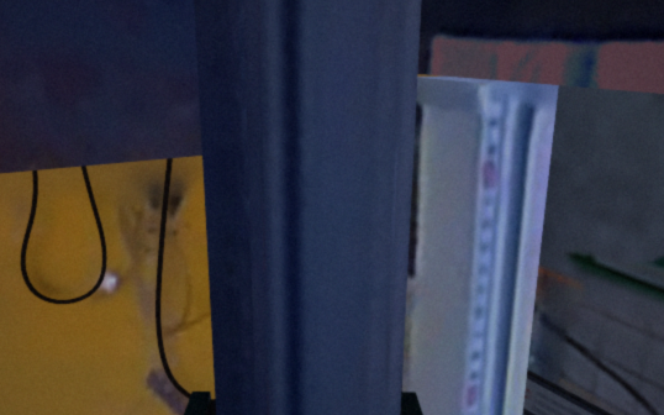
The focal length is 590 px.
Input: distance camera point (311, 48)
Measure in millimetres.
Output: 96mm.
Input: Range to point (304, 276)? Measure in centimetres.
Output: 10.7cm.
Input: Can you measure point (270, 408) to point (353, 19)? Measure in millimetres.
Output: 73mm.
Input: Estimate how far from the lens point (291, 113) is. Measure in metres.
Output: 0.099m.
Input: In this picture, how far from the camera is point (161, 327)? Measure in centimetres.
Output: 103.0cm.
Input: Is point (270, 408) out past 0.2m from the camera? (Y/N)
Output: N.
